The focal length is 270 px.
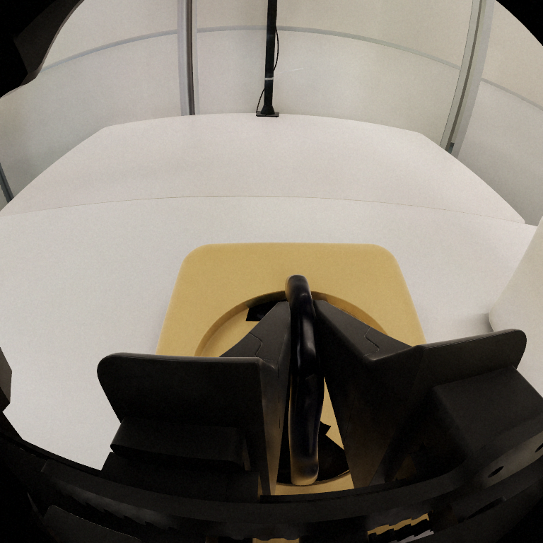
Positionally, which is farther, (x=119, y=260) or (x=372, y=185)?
(x=372, y=185)

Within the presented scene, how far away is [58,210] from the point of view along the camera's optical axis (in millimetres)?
369

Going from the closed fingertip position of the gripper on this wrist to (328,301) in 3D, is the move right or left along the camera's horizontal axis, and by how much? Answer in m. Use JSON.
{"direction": "right", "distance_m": 0.025}

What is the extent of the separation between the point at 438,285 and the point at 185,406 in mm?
321

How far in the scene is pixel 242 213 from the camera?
36.0cm

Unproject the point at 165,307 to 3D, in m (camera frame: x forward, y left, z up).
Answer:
(0.246, 0.101, -0.034)

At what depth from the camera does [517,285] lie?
0.192 m

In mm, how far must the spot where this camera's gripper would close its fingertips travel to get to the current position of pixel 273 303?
59

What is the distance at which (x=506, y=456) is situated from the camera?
2.1cm

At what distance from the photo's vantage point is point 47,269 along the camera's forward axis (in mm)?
272

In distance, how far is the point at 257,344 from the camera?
6.9 cm

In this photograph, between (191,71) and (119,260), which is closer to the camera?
(119,260)

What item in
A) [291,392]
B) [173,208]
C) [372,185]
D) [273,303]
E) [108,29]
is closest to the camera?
[291,392]

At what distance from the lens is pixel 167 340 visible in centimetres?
14.9

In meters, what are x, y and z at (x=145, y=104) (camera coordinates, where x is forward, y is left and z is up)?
(0.762, 0.441, 0.582)

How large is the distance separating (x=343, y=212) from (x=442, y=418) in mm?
365

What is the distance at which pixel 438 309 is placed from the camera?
0.256 metres

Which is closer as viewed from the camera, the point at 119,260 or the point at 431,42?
the point at 119,260

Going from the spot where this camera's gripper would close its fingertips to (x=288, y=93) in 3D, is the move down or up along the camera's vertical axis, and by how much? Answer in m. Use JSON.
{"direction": "up", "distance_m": 0.618}

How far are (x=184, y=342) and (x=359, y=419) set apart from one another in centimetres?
11.0

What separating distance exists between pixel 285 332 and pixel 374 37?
1.020 meters

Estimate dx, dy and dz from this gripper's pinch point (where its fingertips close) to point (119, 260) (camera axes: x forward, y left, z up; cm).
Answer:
(17.6, 19.0, 3.0)

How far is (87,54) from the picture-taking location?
1.886 ft

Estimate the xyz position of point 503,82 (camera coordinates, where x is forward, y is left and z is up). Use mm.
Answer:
(584, -879, 716)

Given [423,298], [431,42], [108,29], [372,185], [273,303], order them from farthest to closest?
[431,42], [108,29], [372,185], [423,298], [273,303]

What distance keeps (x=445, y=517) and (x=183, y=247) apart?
0.318m

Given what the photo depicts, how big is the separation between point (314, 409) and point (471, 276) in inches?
13.01
